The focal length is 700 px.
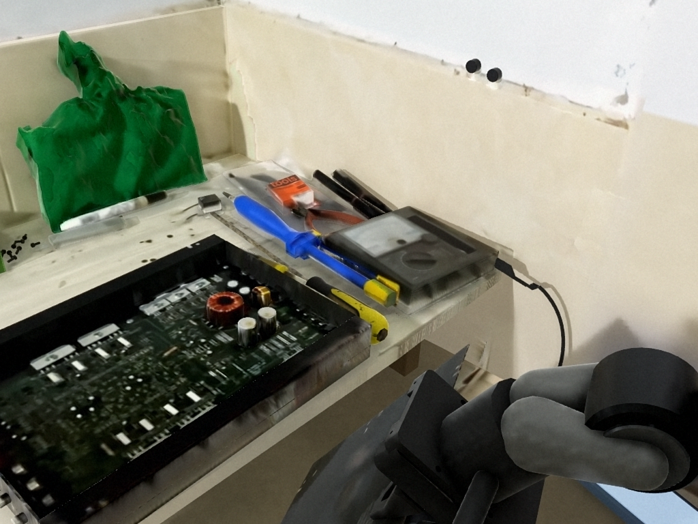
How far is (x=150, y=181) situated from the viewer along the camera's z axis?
3.144 feet

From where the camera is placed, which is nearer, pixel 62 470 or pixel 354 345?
pixel 62 470

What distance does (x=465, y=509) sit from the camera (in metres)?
0.362

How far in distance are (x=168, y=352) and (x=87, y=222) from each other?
308 mm

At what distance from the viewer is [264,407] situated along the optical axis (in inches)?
23.59

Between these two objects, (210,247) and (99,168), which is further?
(99,168)

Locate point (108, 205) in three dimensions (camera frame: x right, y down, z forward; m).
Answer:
(-0.319, -0.074, 0.923)

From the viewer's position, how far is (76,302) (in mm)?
694

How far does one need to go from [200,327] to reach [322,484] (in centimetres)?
20.1

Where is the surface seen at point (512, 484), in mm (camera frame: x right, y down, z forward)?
(89, 121, 379)

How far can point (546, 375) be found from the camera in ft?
1.256

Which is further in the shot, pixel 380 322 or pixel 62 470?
pixel 380 322

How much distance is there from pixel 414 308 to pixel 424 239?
4.57 inches

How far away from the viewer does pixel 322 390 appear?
2.170ft

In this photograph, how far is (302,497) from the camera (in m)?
0.664

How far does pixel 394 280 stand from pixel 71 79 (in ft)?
1.608

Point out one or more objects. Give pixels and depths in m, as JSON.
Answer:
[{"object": "grey analog multimeter", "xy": [412, 262], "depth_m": 0.802}, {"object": "white marker pen", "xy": [114, 213], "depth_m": 0.919}, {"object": "translucent plastic tube", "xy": [58, 239], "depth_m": 0.858}, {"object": "green bag", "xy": [161, 146], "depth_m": 0.952}]

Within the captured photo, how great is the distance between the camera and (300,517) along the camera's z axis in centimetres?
61.9
